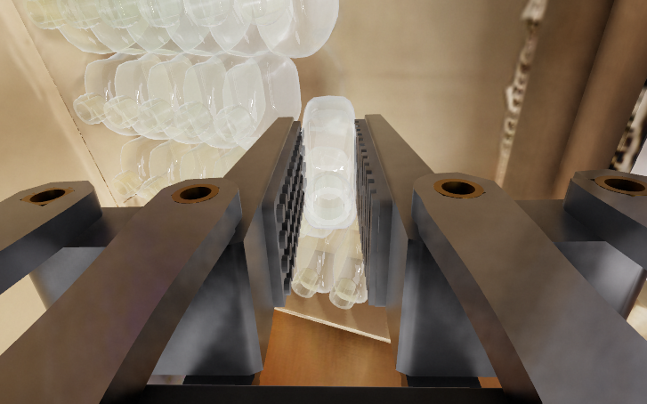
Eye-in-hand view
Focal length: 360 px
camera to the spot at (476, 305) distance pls Approximately 0.030 meters.
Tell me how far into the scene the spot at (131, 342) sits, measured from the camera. Approximately 0.025 meters.
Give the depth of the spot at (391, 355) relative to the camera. Roughly 0.175 meters from the viewpoint.
